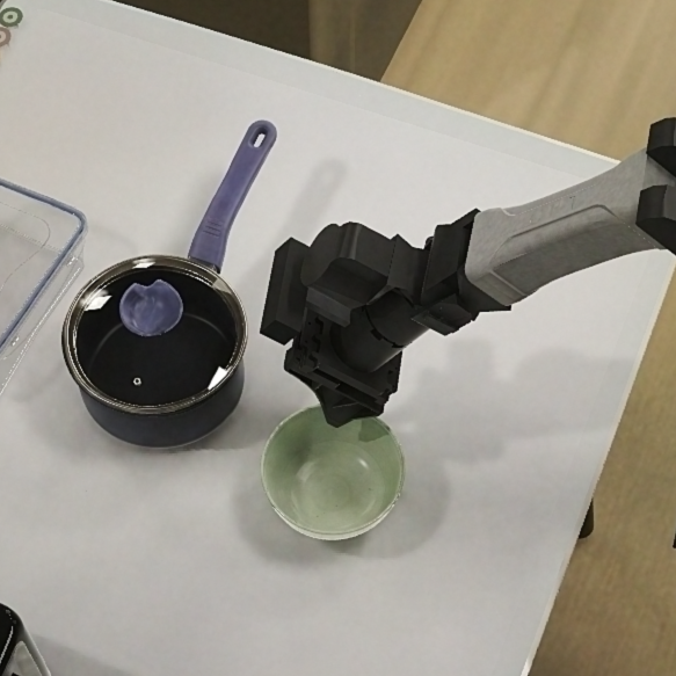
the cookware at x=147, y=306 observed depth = 1.9 m.
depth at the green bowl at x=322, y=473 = 1.9 m.
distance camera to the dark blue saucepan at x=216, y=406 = 1.9 m.
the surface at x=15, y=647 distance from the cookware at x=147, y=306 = 0.4 m.
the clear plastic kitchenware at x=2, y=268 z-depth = 1.9 m.
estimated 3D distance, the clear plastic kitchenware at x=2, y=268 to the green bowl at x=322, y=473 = 0.4 m.
